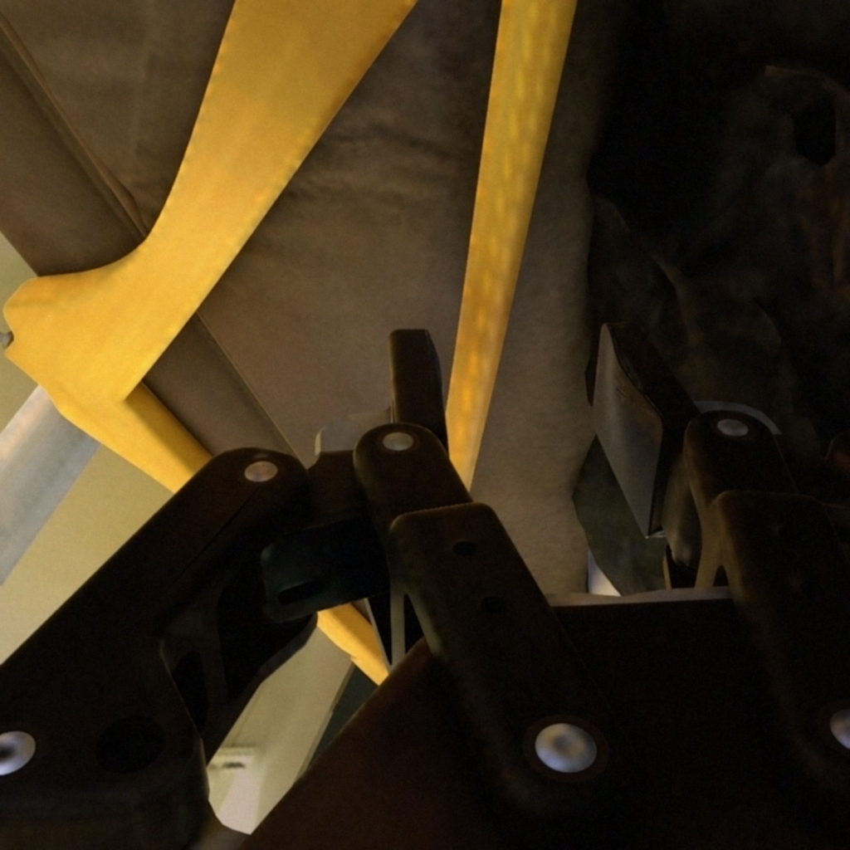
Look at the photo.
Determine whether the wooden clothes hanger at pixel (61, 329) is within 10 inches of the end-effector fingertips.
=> Yes
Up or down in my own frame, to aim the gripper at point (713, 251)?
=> Up
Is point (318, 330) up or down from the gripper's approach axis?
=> Down
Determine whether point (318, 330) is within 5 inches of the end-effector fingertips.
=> Yes
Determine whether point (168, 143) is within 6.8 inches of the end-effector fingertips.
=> Yes
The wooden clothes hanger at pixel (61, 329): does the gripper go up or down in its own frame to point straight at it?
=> Down
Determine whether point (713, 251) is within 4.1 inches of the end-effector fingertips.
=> Yes
